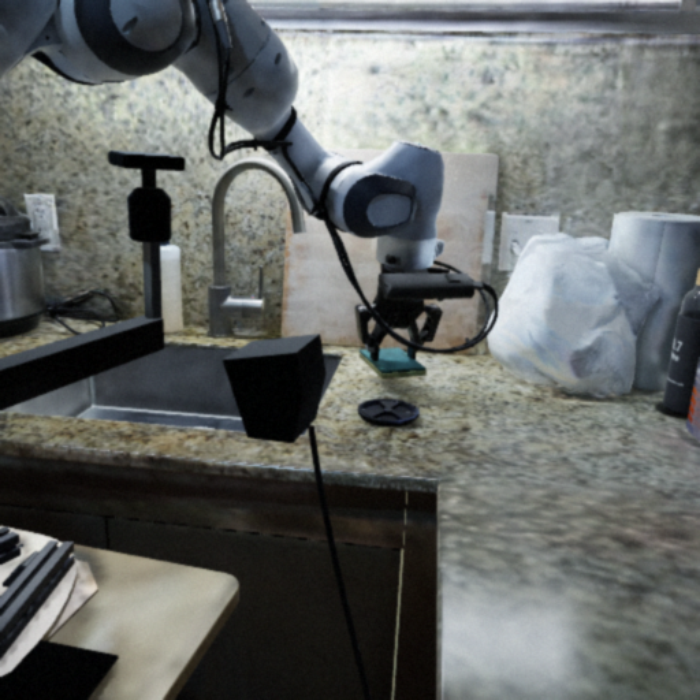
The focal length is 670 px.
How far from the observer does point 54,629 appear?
613 mm

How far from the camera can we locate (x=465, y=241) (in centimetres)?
127.7

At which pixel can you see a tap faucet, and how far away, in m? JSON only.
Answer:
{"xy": [224, 305], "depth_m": 1.346}

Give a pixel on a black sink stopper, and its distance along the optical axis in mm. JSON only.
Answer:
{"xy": [378, 413], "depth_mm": 974}

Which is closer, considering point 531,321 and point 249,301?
point 531,321

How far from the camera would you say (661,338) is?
1.114m

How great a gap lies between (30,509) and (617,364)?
90.1 centimetres

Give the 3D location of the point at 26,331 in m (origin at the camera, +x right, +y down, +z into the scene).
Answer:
(-0.637, -0.036, 1.328)

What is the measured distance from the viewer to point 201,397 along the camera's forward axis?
1.346 metres

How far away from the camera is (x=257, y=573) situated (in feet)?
2.953

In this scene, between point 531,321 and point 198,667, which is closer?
point 198,667

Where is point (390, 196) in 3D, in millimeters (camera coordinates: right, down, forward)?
(54, -207, 908)

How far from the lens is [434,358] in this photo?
4.182 feet

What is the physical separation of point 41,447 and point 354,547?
16.55 inches

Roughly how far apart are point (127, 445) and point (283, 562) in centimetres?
25.5

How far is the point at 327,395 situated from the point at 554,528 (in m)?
0.452

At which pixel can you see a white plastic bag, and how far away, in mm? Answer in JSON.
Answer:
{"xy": [550, 305], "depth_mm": 1072}

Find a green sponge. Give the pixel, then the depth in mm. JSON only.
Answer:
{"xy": [393, 358], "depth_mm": 1103}

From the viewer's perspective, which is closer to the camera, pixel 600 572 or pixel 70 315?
pixel 600 572

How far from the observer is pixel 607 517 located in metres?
0.733

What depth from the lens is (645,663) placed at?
1.714 feet

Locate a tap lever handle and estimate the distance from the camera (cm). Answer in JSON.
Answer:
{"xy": [257, 304], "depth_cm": 134.1}
